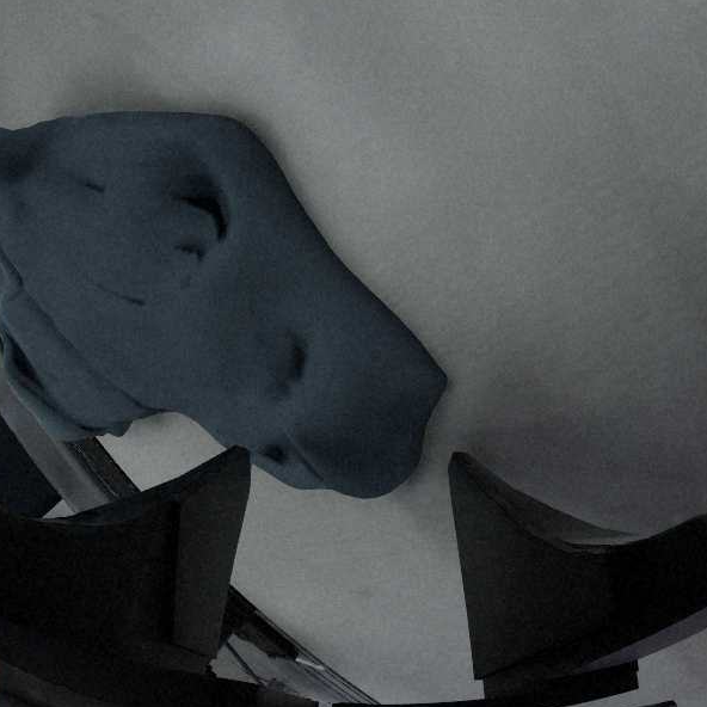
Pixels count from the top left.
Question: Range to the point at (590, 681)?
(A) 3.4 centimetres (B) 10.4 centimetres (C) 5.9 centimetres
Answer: C

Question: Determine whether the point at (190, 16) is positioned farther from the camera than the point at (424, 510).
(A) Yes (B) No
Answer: B

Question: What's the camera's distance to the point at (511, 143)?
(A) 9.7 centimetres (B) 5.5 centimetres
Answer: A

